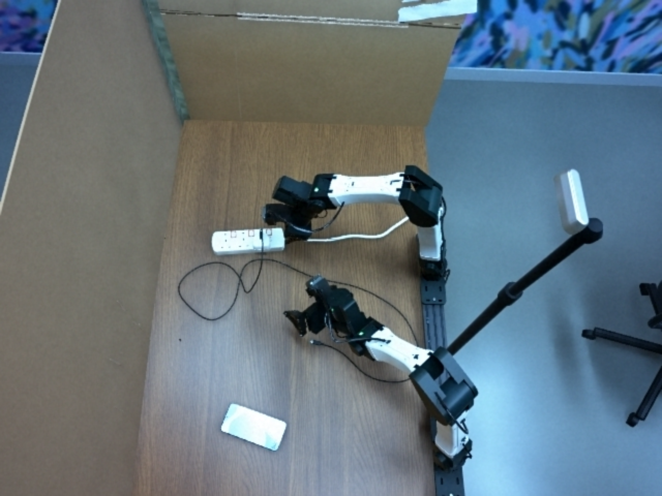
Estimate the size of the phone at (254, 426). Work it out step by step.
Physical size ≈ 15.8 cm
Endpoints: (225, 416), (282, 437)
Size in the image = √((282 − 225)² + (437 − 416)²) = 61 px
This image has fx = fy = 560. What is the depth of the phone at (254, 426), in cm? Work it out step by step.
Depth = focal length × physical size / size in the image = 560 × 15.8 / 61 = 145.0 cm
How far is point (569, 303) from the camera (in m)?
2.436
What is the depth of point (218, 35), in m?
1.510
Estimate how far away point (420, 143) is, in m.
1.850
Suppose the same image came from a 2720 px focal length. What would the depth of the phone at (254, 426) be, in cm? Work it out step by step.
Depth = focal length × physical size / size in the image = 2720 × 15.8 / 61 = 704.5 cm
